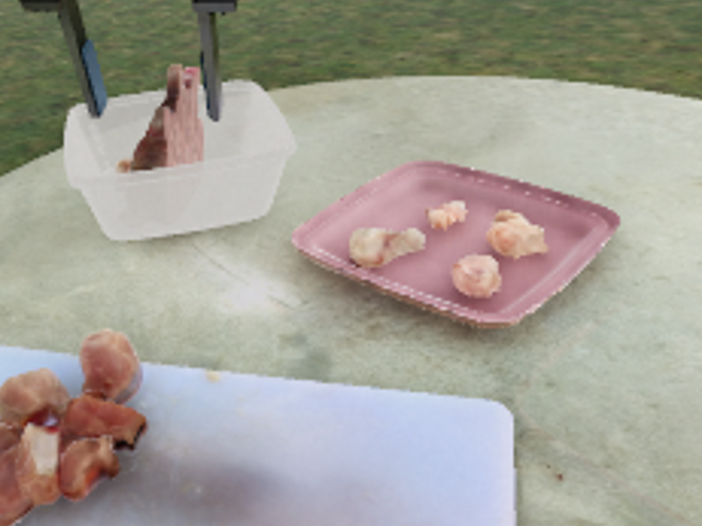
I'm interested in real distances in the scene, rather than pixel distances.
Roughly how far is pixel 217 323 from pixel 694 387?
0.861ft

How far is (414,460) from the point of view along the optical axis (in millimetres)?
358

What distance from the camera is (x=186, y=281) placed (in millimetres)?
497

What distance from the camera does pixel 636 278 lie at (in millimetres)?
499

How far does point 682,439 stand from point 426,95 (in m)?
0.486

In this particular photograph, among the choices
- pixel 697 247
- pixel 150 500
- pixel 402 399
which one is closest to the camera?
pixel 150 500

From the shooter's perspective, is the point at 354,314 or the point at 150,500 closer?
the point at 150,500

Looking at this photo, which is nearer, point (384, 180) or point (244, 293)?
point (244, 293)

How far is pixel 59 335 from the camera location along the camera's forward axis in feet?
1.460

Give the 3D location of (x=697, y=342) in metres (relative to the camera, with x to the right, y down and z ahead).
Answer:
(0.188, 0.045, 0.444)

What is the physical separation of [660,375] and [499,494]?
130mm

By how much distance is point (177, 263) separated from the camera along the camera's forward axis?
0.517 meters

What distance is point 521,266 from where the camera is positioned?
0.506 metres

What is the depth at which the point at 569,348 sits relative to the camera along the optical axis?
1.439ft

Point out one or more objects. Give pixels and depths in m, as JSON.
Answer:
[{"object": "white cutting board", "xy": [265, 484], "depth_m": 0.342}, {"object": "white topped chicken chunk", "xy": [31, 460], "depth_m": 0.321}]

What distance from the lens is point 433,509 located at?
0.334 metres

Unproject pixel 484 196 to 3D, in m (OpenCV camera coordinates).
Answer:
(0.096, -0.049, 0.581)

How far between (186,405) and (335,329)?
0.350 feet
